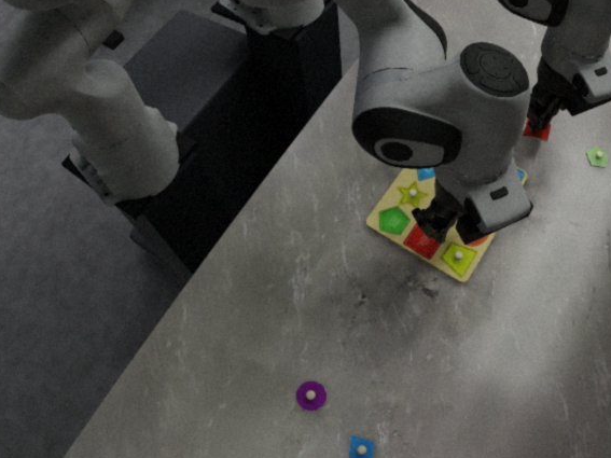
| lens-to-point (44, 209) distance | 1771 mm. |
| sensor-to-point (480, 456) distance | 673 mm. |
| point (32, 365) distance from viewpoint | 1539 mm. |
